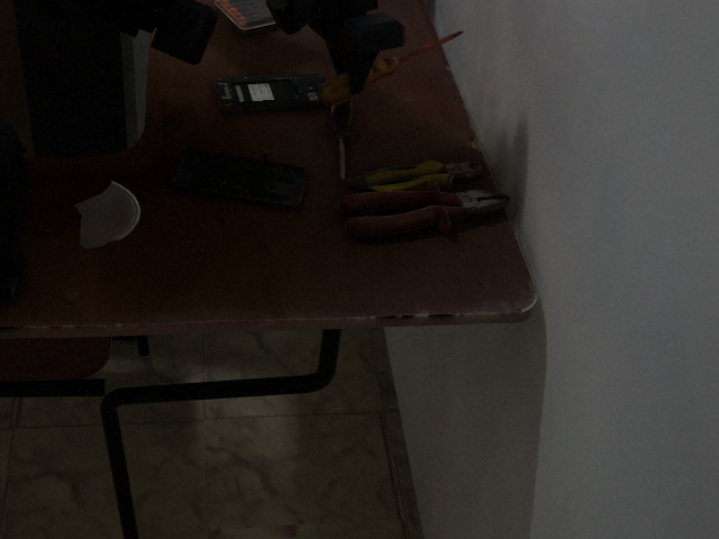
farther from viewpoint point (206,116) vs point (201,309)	point (206,116)
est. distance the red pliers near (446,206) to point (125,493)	0.62 meters
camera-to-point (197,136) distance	1.16 meters
